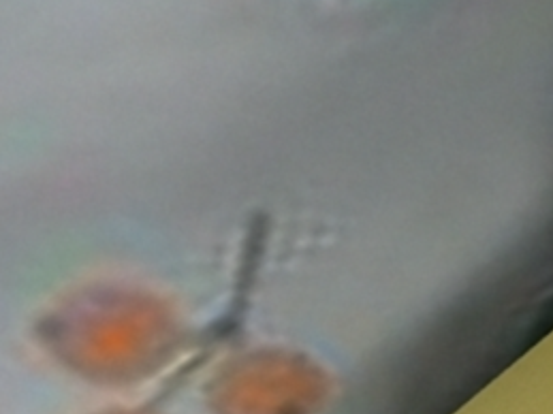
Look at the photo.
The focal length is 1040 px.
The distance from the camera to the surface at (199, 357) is 0.17 m.
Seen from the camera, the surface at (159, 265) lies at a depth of 0.16 m.
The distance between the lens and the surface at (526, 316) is 0.18 m.
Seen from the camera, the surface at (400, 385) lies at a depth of 0.19 m.
